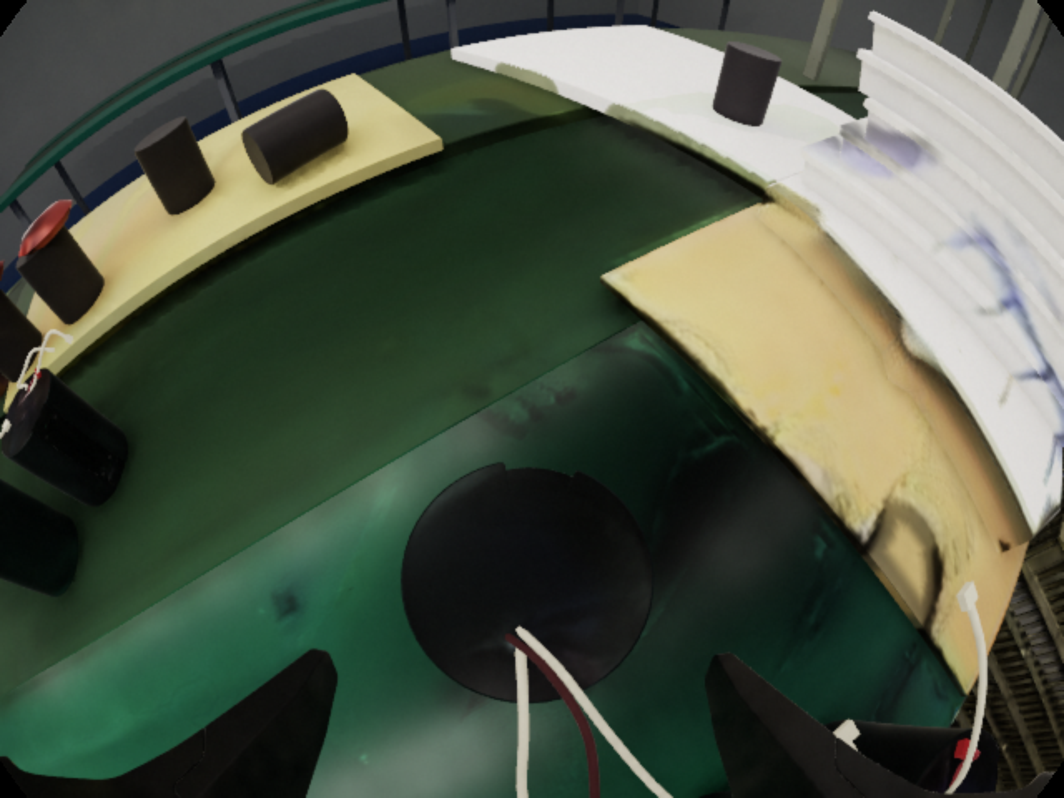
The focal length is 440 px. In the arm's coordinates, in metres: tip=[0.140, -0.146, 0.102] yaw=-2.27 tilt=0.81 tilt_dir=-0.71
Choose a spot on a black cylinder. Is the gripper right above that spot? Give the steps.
Black cylinder: at (514, 602)
Where the gripper would land: (521, 673)
Offset right in the picture ≈ -0.002 m
Offset up in the picture ≈ 0.021 m
Picture right, in the arm's axes = (cos(yaw), sin(yaw)) = (cos(-2.27), sin(-2.27)) = (-0.644, -0.765)
Picture up, in the arm's axes = (-sin(yaw), cos(yaw)) = (0.765, -0.644)
Move = offset right × picture right + offset up × picture up = -0.002 × (-0.644, -0.765) + 0.021 × (0.765, -0.644) = (0.017, -0.012) m
Goal = tip + move = (0.140, -0.146) + (0.017, -0.012) = (0.157, -0.158) m
Length of the move = √(0.017² + (-0.012)²) = 0.021 m
Lined up (within 0.02 m)? 0.021 ≥ 0.02, so no
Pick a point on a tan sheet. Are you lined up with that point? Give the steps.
Tan sheet: at (885, 474)
Where the gripper would land: (521, 673)
Offset right in the picture ≈ 0.241 m
Offset up in the picture ≈ 0.083 m
Picture right, in the arm's axes = (cos(yaw), sin(yaw)) = (cos(-2.27), sin(-2.27)) = (-0.644, -0.765)
Picture up, in the arm's axes = (-sin(yaw), cos(yaw)) = (0.765, -0.644)
Move = offset right × picture right + offset up × picture up = 0.241 × (-0.644, -0.765) + 0.083 × (0.765, -0.644) = (-0.092, -0.238) m
Goal = tip + move = (0.140, -0.146) + (-0.092, -0.238) = (0.048, -0.384) m
Length of the move = √((-0.092)² + (-0.238)²) = 0.255 m
Lined up (within 0.02 m)? 0.255 ≥ 0.02, so no
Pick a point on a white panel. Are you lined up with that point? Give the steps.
White panel: at (958, 386)
Where the gripper would land: (521, 673)
Offset right in the picture ≈ 0.321 m
Offset up in the picture ≈ 0.130 m
Picture right, in the arm's axes = (cos(yaw), sin(yaw)) = (cos(-2.27), sin(-2.27)) = (-0.644, -0.765)
Picture up, in the arm's axes = (-sin(yaw), cos(yaw)) = (0.765, -0.644)
Move = offset right × picture right + offset up × picture up = 0.321 × (-0.644, -0.765) + 0.130 × (0.765, -0.644) = (-0.107, -0.329) m
Goal = tip + move = (0.140, -0.146) + (-0.107, -0.329) = (0.033, -0.475) m
Length of the move = √((-0.107)² + (-0.329)²) = 0.346 m
Lined up (within 0.02 m)? 0.346 ≥ 0.02, so no
